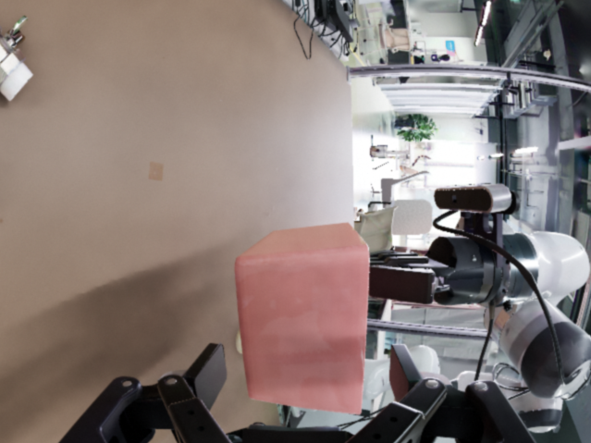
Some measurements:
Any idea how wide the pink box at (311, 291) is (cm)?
I'd estimate 7.0 cm.
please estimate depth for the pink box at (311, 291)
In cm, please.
15.5 cm from the camera.
